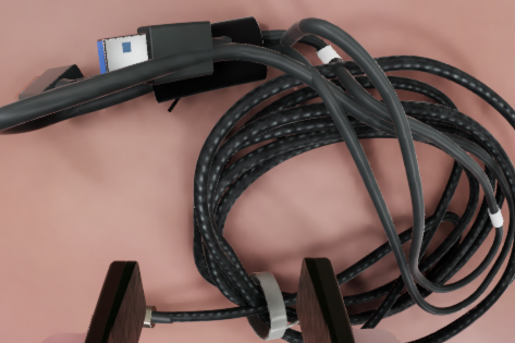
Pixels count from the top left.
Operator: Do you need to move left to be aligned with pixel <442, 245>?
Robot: no
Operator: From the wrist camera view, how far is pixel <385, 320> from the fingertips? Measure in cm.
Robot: 12.2 cm
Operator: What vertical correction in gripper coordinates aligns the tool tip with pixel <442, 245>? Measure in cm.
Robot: down: 1.3 cm
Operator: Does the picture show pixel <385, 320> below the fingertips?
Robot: yes
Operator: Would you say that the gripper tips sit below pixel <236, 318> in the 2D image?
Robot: no
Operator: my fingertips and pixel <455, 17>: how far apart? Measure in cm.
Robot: 13.3 cm
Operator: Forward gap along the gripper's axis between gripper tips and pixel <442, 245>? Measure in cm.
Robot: 3.2 cm
